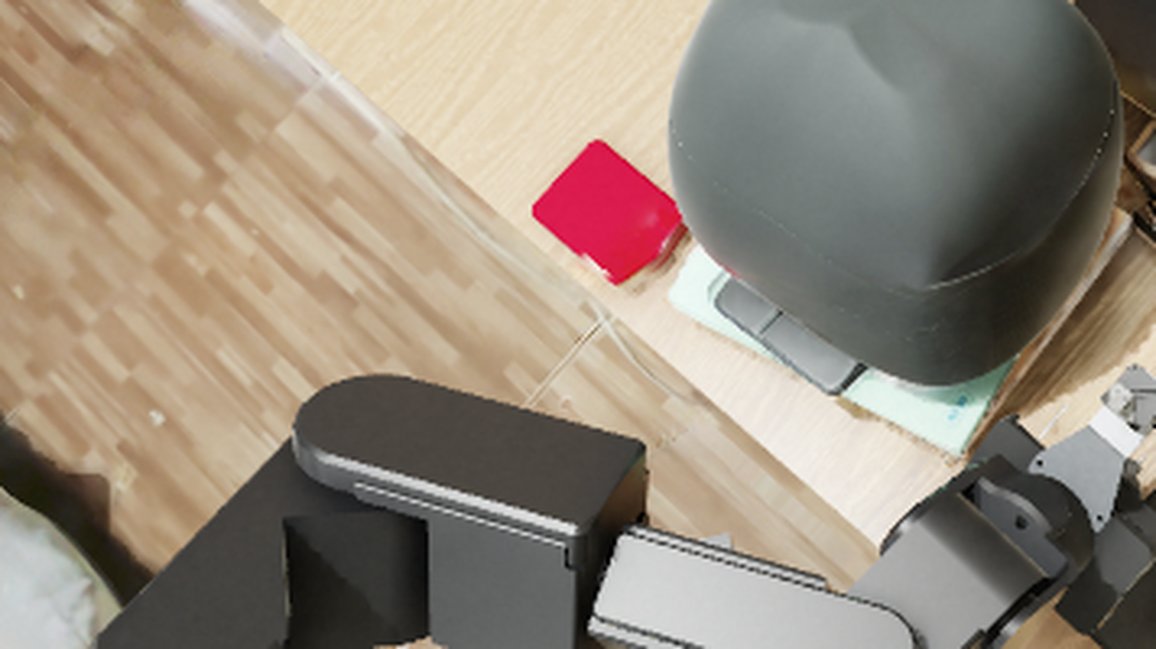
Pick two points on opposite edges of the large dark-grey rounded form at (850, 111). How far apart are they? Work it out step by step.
Physical size ≈ 24.6 cm
Opposite edges: (698, 25), (1096, 252)
Apparent size = √((1096 − 698)² + (252 − 25)²) = 458 px
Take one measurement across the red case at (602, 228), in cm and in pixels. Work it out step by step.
Physical size ≈ 6.6 cm
Opposite edges: (578, 258), (645, 177)
Apparent size = √((645 − 578)² + (258 − 177)²) = 105 px
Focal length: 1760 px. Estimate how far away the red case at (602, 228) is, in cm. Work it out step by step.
Depth = focal length × physical size / apparent size = 1760 × 6.6 / 105 = 110.6 cm
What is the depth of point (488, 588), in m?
0.817
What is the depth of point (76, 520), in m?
2.027
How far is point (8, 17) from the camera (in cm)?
226.6
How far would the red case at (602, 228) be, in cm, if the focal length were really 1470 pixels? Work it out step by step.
Depth = focal length × physical size / apparent size = 1470 × 6.6 / 105 = 92.4 cm
